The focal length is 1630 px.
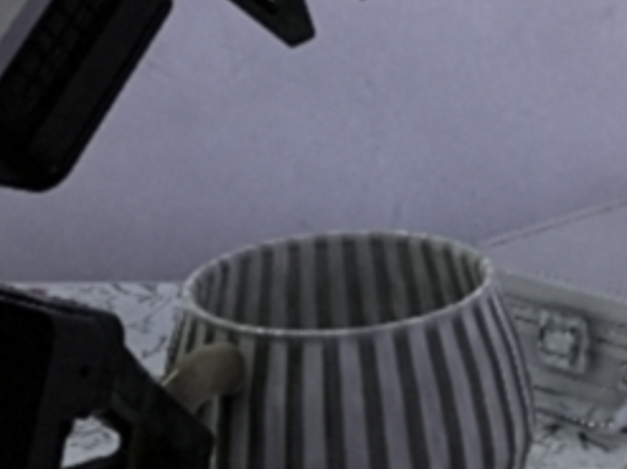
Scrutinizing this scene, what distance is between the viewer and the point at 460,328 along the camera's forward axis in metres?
0.42

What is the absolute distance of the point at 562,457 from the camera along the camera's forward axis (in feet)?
2.69

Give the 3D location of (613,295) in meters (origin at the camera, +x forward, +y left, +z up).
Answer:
(0.869, -0.161, -0.033)

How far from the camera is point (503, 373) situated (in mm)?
433

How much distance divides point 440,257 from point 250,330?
82 mm

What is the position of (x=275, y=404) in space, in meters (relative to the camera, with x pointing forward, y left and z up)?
(0.415, 0.010, -0.043)

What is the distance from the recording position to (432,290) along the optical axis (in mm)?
489

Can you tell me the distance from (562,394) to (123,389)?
1.877 ft

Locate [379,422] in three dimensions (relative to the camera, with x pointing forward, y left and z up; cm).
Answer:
(41.0, -1.7, -4.7)

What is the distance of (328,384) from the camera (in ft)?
1.35

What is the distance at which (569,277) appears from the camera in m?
0.91

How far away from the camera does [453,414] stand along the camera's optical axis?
41.7cm

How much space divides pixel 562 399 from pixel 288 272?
440 millimetres

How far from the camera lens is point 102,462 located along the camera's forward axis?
1.322 feet

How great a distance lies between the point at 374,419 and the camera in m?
0.41
